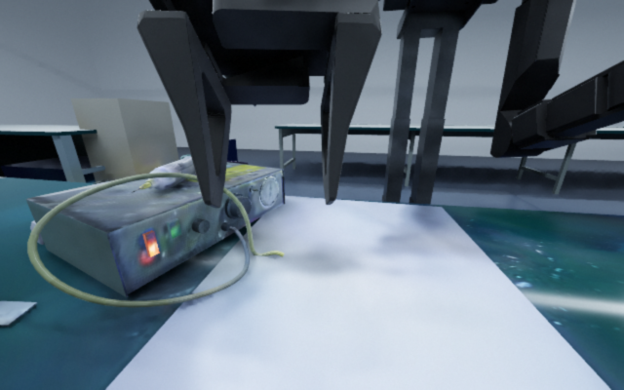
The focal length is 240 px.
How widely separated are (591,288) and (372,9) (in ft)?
0.936

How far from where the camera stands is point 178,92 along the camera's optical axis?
9.7 centimetres

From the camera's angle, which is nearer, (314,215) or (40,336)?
(40,336)

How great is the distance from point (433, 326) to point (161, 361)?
17.4 centimetres

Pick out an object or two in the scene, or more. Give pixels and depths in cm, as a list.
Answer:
- flat grey strip (19, 307): 17.8 cm
- pale yellow hose (31, 254): 15.2 cm

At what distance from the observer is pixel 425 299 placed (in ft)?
0.610

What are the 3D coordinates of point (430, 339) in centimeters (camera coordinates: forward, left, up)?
(15.3, -7.6, -9.3)

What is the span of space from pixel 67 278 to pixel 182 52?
243 mm

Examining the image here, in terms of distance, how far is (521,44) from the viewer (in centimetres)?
52.6

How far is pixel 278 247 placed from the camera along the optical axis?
25.9cm

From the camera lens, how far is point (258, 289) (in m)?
0.197

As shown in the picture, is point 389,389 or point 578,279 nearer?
point 389,389

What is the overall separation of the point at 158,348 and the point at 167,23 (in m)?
0.175

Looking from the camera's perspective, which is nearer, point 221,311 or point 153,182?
point 221,311

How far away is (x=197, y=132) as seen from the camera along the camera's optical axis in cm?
10.0

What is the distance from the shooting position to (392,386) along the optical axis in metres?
0.127

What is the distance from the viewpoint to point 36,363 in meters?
0.141

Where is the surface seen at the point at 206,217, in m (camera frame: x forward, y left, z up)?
(0.247, 0.110, -0.024)
